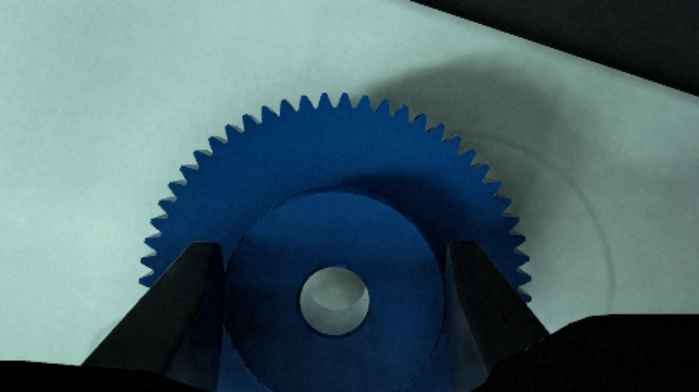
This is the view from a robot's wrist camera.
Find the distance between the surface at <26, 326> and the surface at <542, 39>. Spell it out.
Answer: twelve centimetres
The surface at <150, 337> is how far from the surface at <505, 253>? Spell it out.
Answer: six centimetres
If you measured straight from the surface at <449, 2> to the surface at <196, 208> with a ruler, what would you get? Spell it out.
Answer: seven centimetres
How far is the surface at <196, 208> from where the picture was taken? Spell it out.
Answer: fourteen centimetres
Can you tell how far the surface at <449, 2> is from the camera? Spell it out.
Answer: seventeen centimetres
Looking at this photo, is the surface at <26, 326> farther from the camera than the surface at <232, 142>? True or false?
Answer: true
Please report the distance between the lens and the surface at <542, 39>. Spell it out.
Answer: seventeen centimetres
